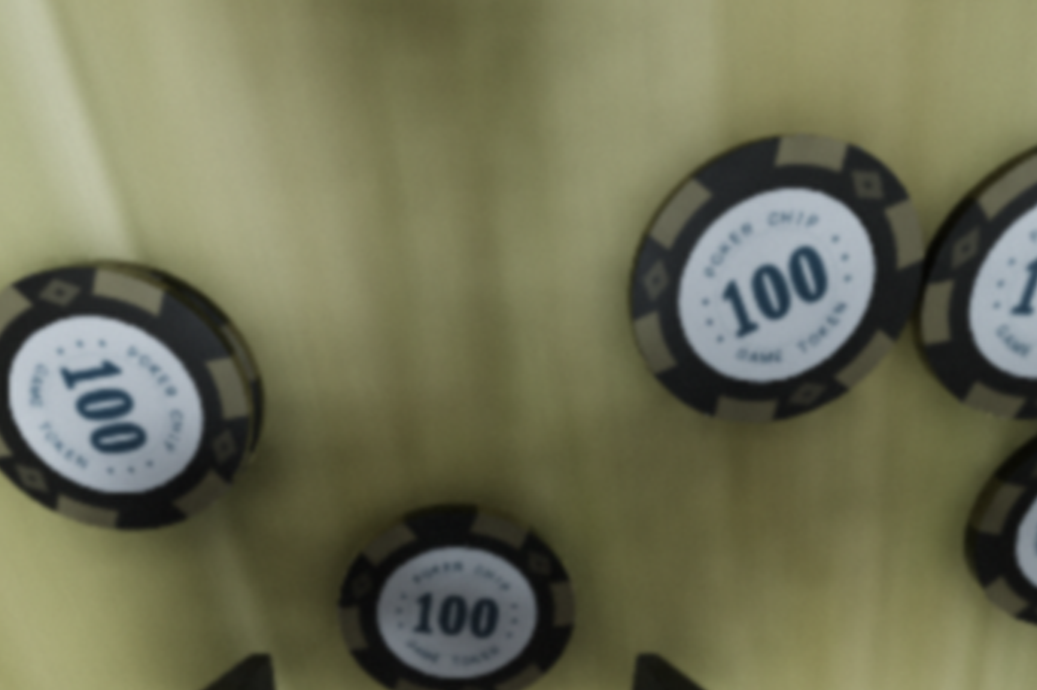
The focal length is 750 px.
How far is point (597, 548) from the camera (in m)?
0.125
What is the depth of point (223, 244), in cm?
10.4
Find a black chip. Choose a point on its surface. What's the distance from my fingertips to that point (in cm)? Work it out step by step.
Where the fingertips would meet: pixel (453, 688), depth ≈ 11.1 cm
Black chip: pixel (415, 612), depth ≈ 12.6 cm
Ahead = object depth − fingertip depth = 12.6 − 11.1 = 1.5 cm
Right of the fingertips ≈ -0.7 cm
Down from the fingertips ≈ -0.8 cm
Distance = √(ahead² + right² + down²) = √(1.5² + (-0.7)² + (-0.8)²) = 1.8 cm
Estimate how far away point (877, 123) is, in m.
0.098
